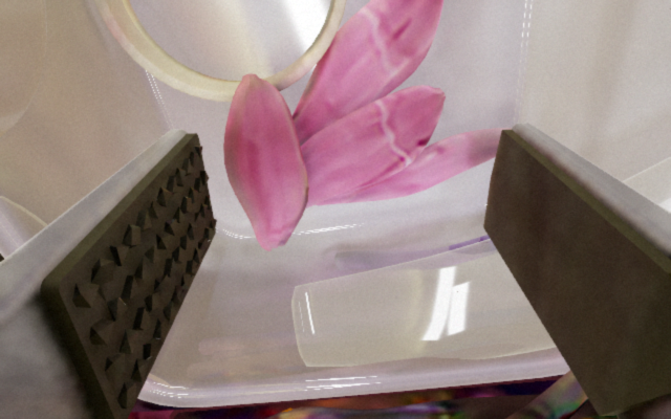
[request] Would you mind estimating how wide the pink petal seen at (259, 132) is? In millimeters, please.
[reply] Close to 19 millimeters.
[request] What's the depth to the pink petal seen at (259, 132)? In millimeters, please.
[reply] 93 millimeters.
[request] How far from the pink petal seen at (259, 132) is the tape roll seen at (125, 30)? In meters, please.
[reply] Straight line: 0.04 meters.
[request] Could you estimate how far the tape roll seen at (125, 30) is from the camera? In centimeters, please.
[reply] That's 9 centimeters.
